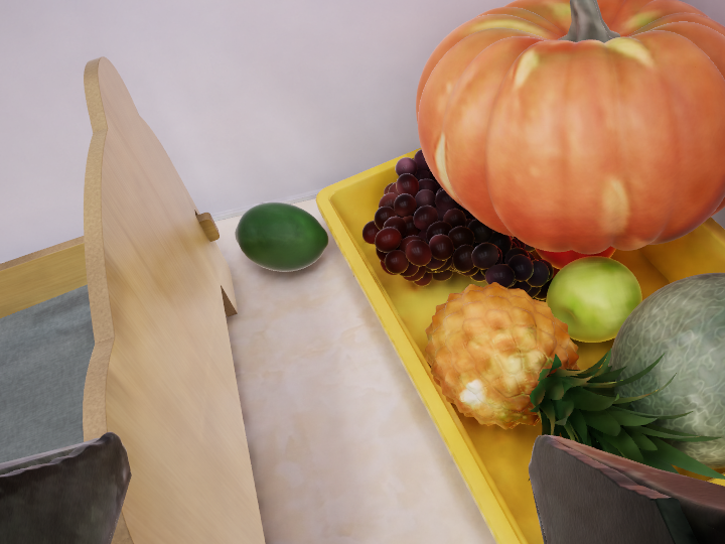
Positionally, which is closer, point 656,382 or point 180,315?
point 656,382

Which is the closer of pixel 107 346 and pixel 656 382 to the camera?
pixel 107 346

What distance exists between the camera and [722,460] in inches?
16.37

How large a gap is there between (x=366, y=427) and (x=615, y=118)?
28.7 cm

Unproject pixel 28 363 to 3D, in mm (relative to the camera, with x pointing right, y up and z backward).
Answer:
(-259, -71, -559)

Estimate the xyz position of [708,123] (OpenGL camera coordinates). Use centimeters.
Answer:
(19.9, 8.6, -41.0)

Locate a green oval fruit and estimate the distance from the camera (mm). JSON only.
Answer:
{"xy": [270, 228], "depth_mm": 623}

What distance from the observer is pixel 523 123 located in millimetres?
424

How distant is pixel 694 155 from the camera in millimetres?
414

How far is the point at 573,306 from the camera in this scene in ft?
1.674

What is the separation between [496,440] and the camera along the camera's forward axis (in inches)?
20.34

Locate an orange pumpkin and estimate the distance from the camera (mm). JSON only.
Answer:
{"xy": [611, 74], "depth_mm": 414}

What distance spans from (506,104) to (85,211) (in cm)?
24.7

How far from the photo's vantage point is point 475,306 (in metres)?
0.480

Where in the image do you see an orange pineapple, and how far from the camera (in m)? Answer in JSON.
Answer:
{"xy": [531, 352], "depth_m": 0.455}

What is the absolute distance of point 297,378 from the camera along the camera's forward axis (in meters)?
0.591

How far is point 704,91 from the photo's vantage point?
409mm

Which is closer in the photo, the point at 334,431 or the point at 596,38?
the point at 596,38

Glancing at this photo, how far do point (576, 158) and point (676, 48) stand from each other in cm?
8.7

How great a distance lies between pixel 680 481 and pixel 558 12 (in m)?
0.481
